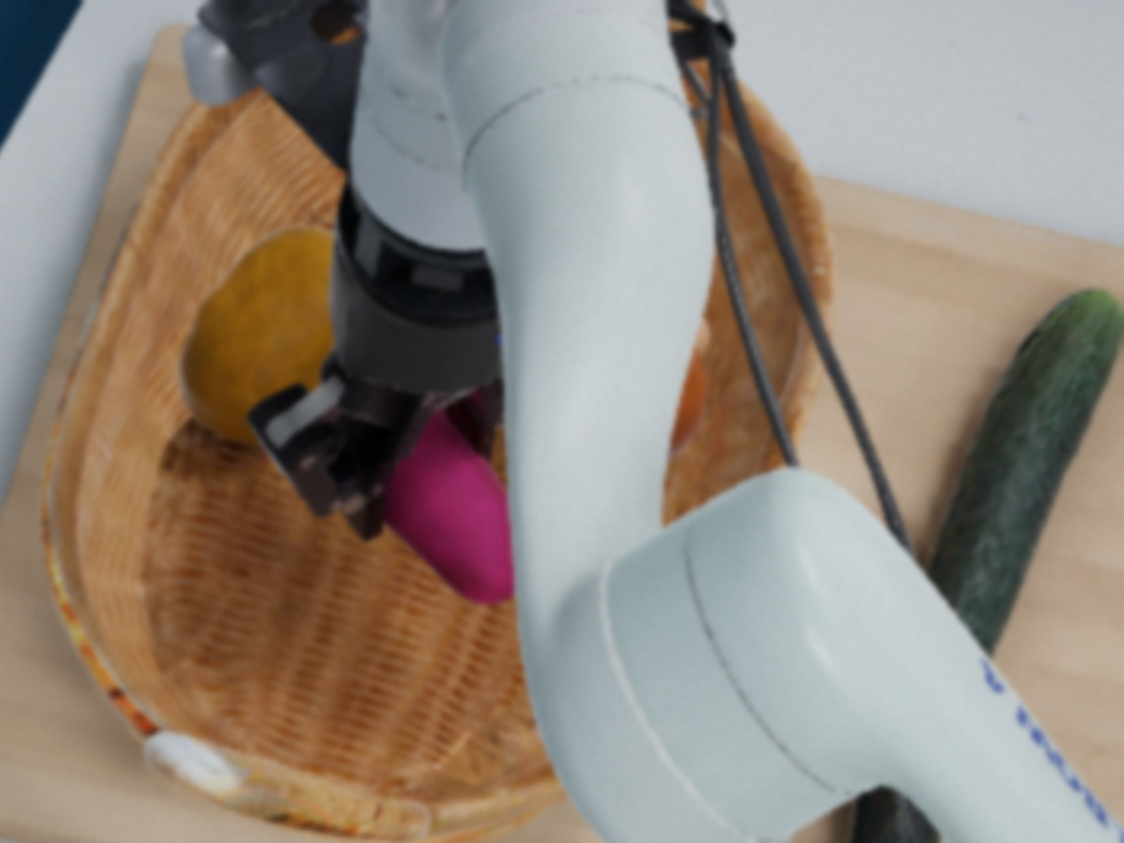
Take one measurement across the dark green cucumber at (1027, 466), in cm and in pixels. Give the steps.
Real size ≈ 3.8 cm
Edges: (970, 443), (1063, 481)
Apparent size = √((1063 - 970)² + (481 - 443)²) = 100 px
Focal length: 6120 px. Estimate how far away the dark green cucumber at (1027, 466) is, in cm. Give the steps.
Distance from the camera = focal length · real size / apparent size = 6120 · 3.8 / 100 = 232.6 cm
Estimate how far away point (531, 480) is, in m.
1.75
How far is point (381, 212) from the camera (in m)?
2.03
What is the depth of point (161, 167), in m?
2.30
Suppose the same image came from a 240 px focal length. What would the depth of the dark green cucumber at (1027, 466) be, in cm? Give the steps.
Distance from the camera = focal length · real size / apparent size = 240 · 3.8 / 100 = 9.1 cm
